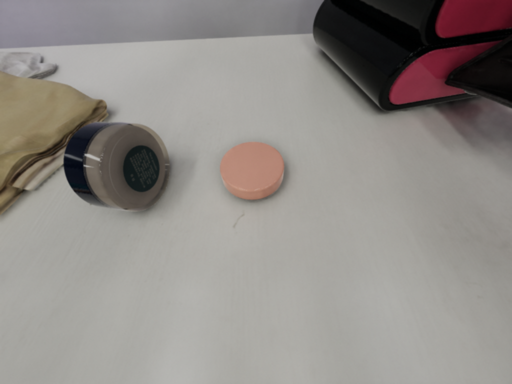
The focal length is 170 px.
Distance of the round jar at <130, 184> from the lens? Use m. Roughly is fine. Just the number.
0.12
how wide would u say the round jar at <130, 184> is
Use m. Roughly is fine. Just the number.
0.06
